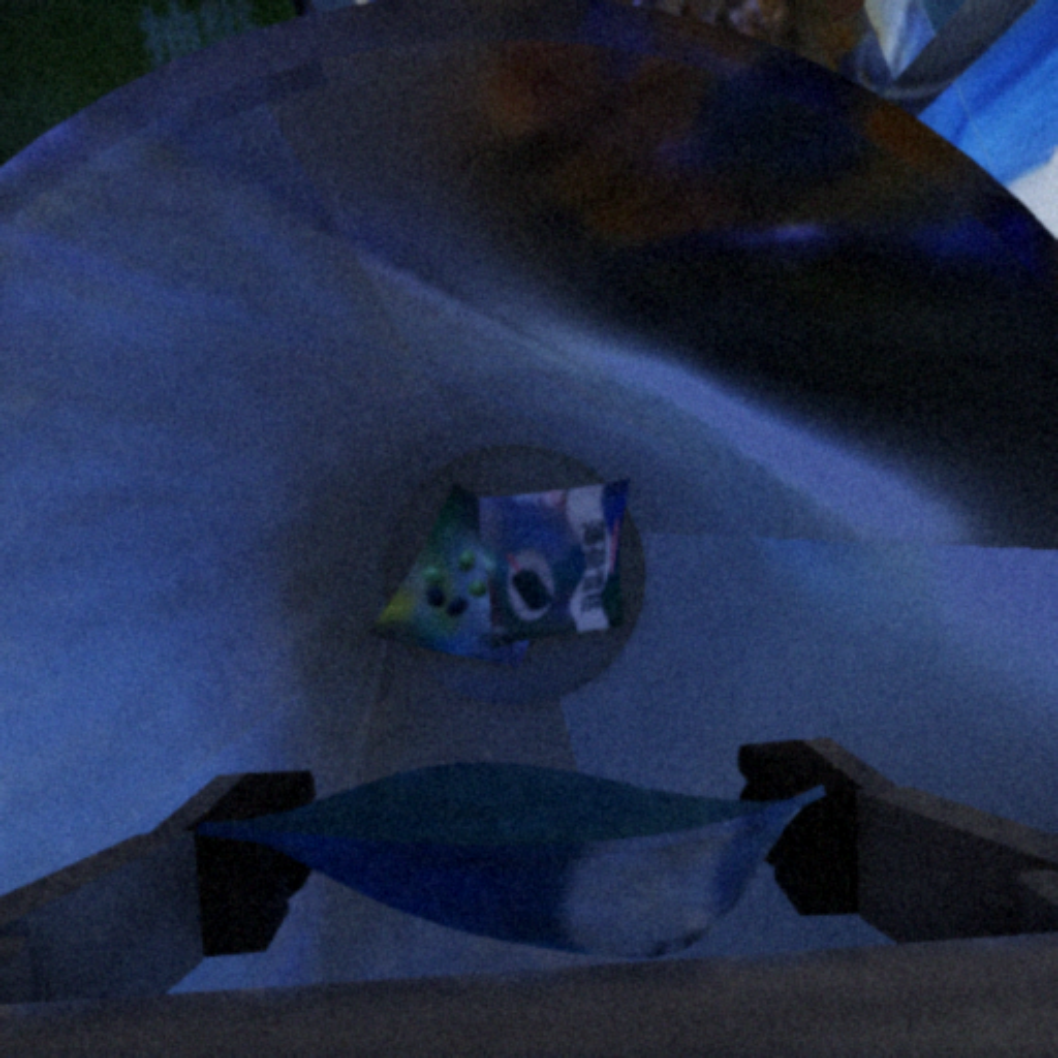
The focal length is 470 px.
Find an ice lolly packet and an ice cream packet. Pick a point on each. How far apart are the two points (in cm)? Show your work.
Ice lolly packet: pixel (453, 594), depth ≈ 28.1 cm
Ice cream packet: pixel (618, 856), depth ≈ 5.5 cm
Gap across the image ≈ 5.6 cm
Depth gap = 28.1 - 5.5 = 22.6 cm
Straight-line distance = √(gap across the image² + depth gap²) = √(5.6² + 22.6²) = 23.3 cm
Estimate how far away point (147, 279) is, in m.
0.083
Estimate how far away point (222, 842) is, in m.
0.063
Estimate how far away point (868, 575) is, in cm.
13.4
